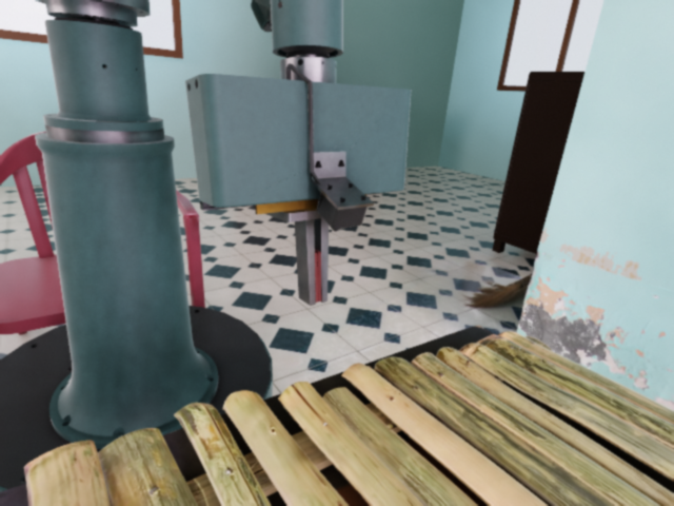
Question: What's the distance to the split bamboo seen at (x=506, y=425) from the camera position? No need to be exact.
Answer: Approx. 12 inches.

Question: Point (x=294, y=451) vs the brown straw broom seen at (x=488, y=295): is the first one farther from the camera? True or false?
Answer: False.

Question: The split bamboo seen at (x=506, y=425) to the brown straw broom seen at (x=488, y=295), how far? No need to be exact.
Answer: Approx. 59 inches.

Question: Is the bamboo slat seen at (x=245, y=407) further back in the scene than point (x=356, y=247)? True or false?
Answer: False.

Question: nearer the camera? point (x=557, y=162) or point (x=486, y=350)
Answer: Point (x=486, y=350).

